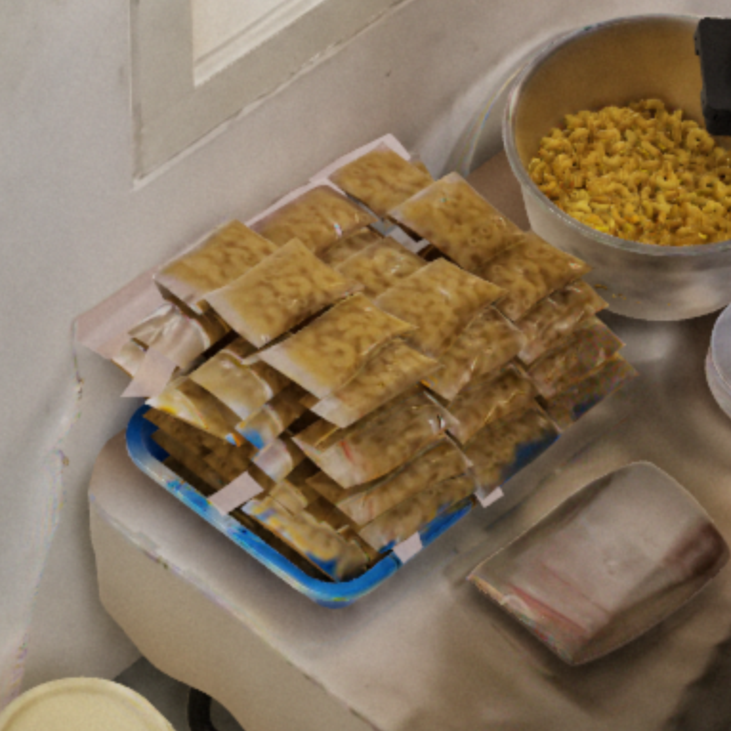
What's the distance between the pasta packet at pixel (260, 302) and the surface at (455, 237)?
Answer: 0.14 meters
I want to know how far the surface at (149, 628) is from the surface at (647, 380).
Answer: 0.35 meters
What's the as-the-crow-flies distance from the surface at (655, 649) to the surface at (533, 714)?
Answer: 0.09 meters
